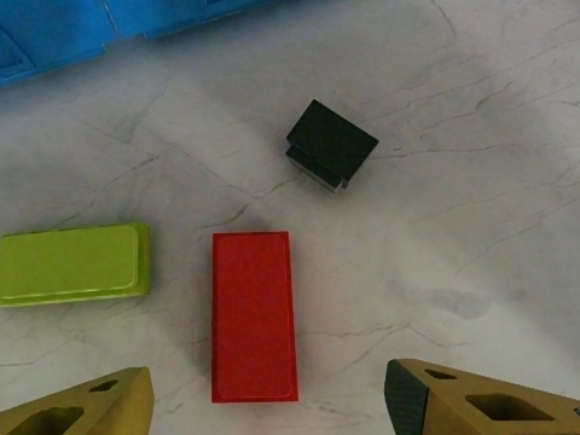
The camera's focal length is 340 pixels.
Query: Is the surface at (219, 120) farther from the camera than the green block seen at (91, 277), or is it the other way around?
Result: The surface at (219, 120)
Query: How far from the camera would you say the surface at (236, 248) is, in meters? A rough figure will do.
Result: 0.13 metres
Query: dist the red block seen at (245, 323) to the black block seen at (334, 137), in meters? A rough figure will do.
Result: 0.08 metres
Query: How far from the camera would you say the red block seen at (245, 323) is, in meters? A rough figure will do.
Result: 0.12 metres
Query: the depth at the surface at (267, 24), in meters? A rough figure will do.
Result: 0.20 metres
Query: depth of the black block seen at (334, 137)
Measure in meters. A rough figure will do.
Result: 0.14 metres
